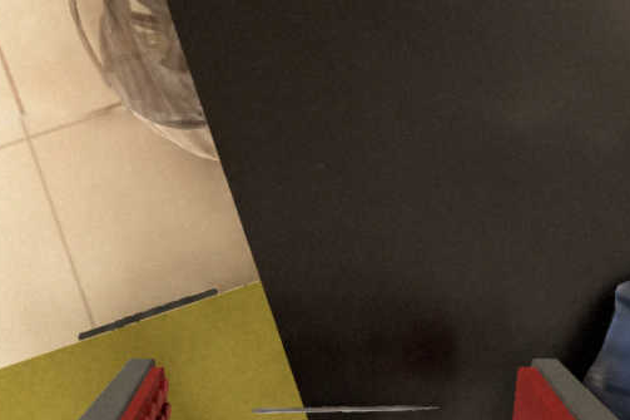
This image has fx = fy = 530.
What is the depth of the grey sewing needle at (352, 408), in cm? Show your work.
Real span ~ 4.5 cm
Edge pixels: (252, 410), (438, 408)
Span in pixels = sqrt((438 - 252)**2 + (410 - 408)**2) = 186 px
Distance from the camera = focal length * real span / span in pixels = 530 * 4.5 / 186 = 12.8 cm
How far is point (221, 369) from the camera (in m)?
0.594
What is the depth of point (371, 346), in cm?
12.8
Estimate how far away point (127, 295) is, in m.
0.870
